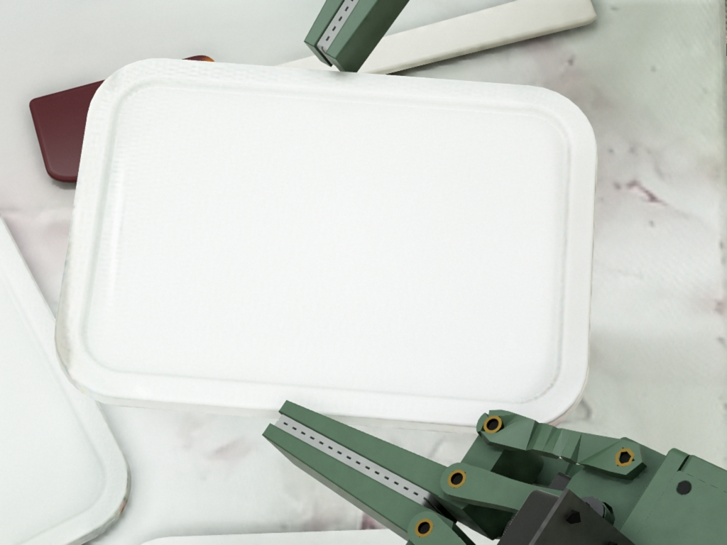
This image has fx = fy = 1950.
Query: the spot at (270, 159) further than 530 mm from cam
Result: yes
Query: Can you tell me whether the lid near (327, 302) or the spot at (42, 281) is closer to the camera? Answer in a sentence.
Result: Checking the lid near (327, 302) against the spot at (42, 281), the one with less depth is the lid near (327, 302).
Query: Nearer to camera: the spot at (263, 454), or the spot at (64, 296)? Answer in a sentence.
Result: The nearer to the camera, of the spot at (263, 454) and the spot at (64, 296), is the spot at (64, 296).
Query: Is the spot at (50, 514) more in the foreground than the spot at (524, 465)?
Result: no
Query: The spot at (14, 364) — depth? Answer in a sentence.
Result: The distance between the camera and the spot at (14, 364) comes out to 814 mm.
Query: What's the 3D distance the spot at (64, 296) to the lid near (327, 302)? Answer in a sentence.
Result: Going straight from the spot at (64, 296) to the lid near (327, 302) covers 90 mm.
